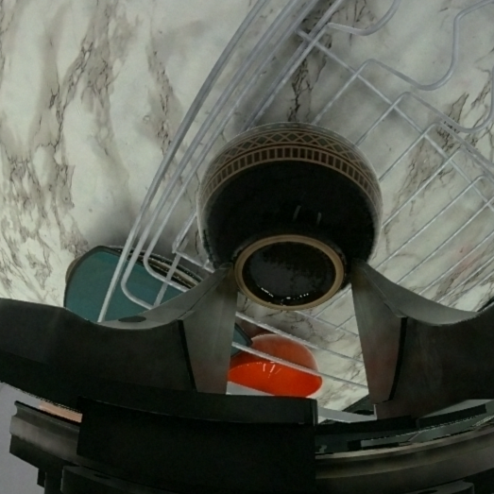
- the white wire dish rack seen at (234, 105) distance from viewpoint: 14.6 cm.
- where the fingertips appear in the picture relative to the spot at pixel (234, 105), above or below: Below.
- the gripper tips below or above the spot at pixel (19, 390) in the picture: Above.
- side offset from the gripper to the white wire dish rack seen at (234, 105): 2.7 cm to the left.
